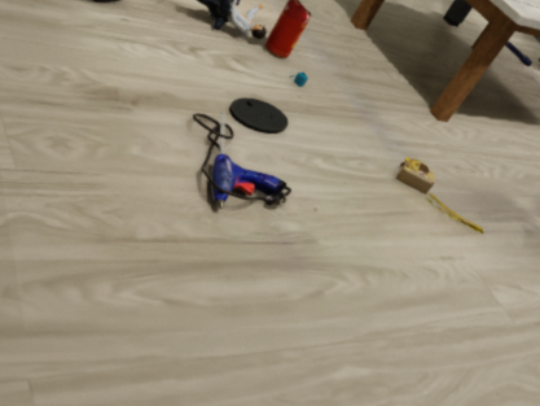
Prompt: Report the point-to-point distance between the red cut can seen at (295, 25) and the beige tape measure seen at (417, 174). (in metres) Just the number.
Response: 0.39

Prompt: Would you say the red cut can seen at (295, 25) sits under 3 m away from the camera? Yes or no?
Response: yes

Prompt: The blue glue gun seen at (259, 182) from the spot at pixel (271, 135), distance? (in metres) Just the number.
Response: 0.18

Prompt: camera distance: the spot at pixel (536, 225) less than the blue glue gun seen at (259, 182)? Yes or no?
Response: no

Prompt: I need to know: is the spot at pixel (271, 135) nearer the camera than the spot at pixel (334, 49) is? Yes or no?
Response: yes

Prompt: Need depth of the beige tape measure seen at (417, 174) from the camera. (in metres) Just the number.
Response: 1.33

Prompt: I'm wondering how far the spot at pixel (18, 4) is from the spot at pixel (523, 123). (in metres) Just the number.
Response: 1.29

Prompt: quick check: the spot at pixel (97, 187) or the spot at pixel (435, 30) closer to cam?
Response: spot at pixel (97, 187)

